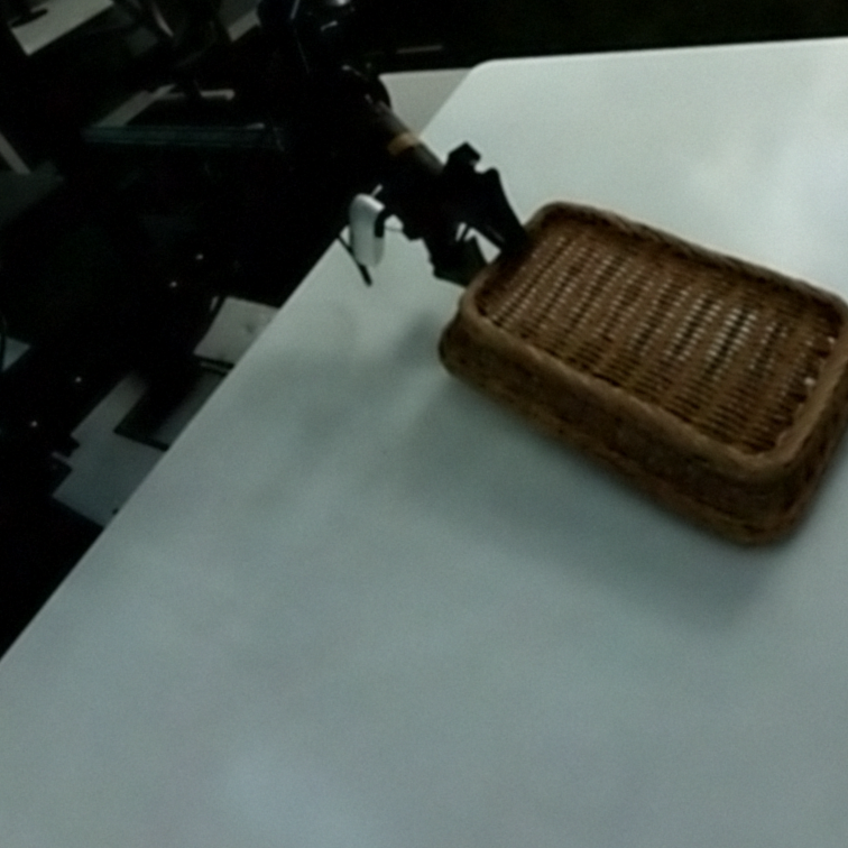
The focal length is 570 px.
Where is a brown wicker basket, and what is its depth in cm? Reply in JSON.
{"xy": [781, 467], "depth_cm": 35.4}
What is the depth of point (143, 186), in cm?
103.8
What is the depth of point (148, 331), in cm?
67.9
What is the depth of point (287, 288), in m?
2.00
